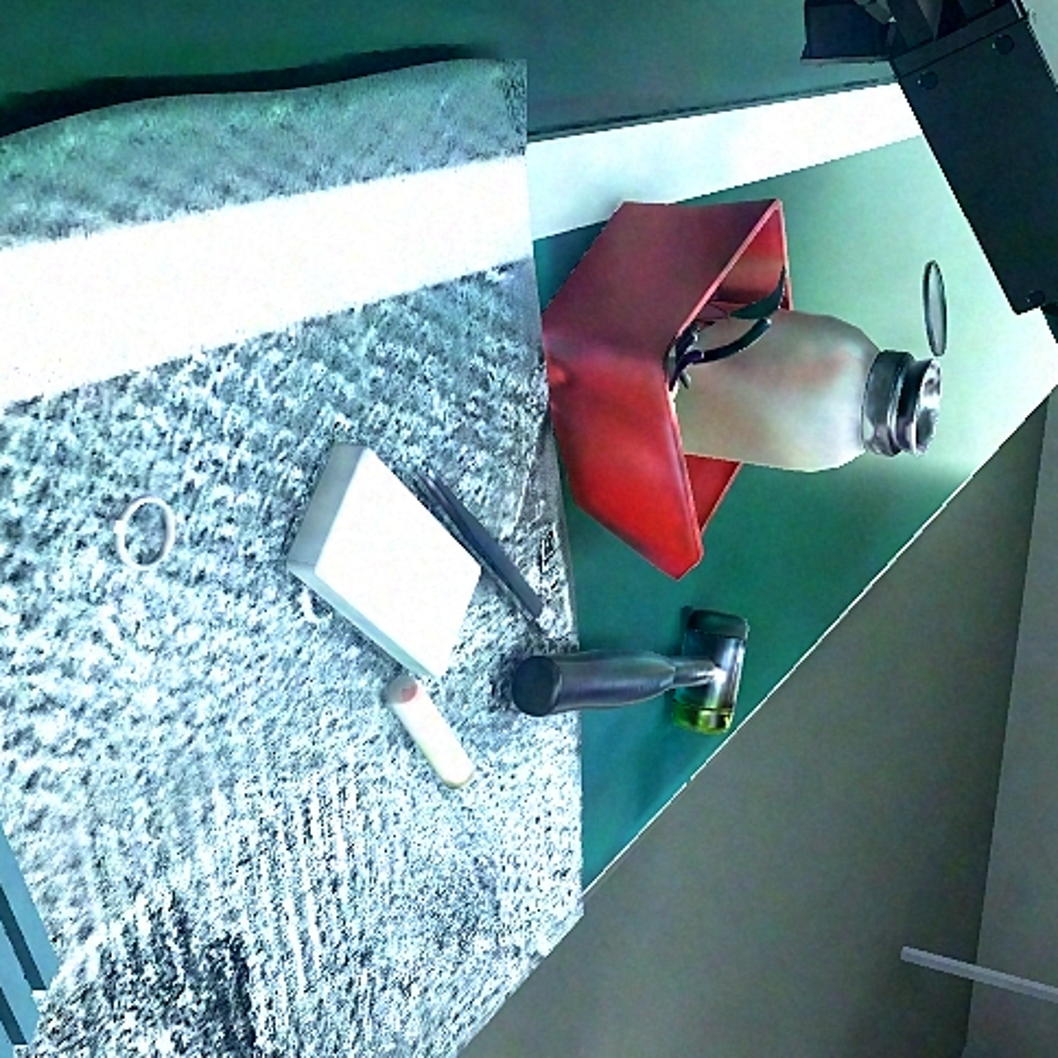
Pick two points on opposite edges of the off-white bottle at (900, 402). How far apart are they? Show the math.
Actual size ≈ 4.2 cm
Edge pixels: (893, 456), (908, 352)
Size in the image = √((908 - 893)² + (456 - 352)²) = 105 px
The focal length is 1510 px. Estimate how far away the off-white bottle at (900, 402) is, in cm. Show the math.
Depth = focal length · actual size / size in the image = 1510 · 4.2 / 105 = 60.4 cm
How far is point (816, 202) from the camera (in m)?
0.85
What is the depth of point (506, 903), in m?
0.64
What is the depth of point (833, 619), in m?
1.04
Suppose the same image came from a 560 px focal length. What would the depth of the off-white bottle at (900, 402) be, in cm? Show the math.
Depth = focal length · actual size / size in the image = 560 · 4.2 / 105 = 22.4 cm
